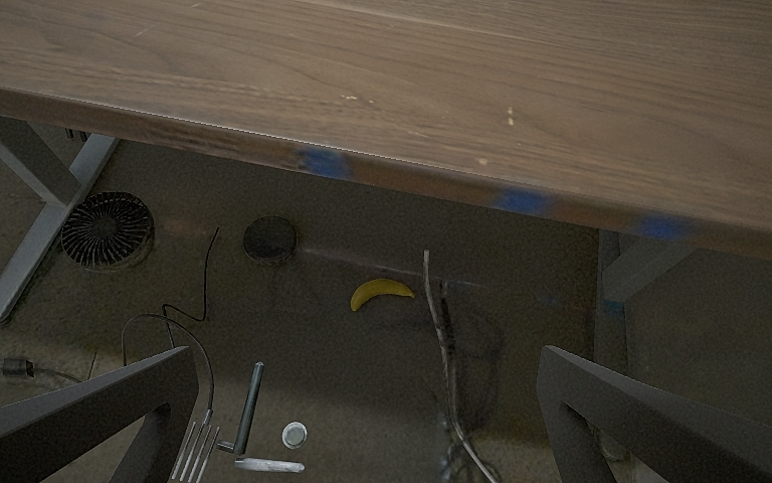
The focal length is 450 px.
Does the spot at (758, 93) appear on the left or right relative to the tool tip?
Pretty sure it's right.
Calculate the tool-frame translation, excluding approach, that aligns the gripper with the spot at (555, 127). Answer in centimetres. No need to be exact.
Go 9 cm right and 4 cm up.
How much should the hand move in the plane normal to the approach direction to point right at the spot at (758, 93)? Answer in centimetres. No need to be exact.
Shift 22 cm right and 6 cm up.
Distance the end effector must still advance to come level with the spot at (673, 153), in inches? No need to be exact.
Roughly 5 in.
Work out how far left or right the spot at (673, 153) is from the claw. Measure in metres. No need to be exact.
Close to 0.15 m right.
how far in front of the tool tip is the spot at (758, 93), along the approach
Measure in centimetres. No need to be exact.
I'd say 17 cm.
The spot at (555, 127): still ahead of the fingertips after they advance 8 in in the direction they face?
no
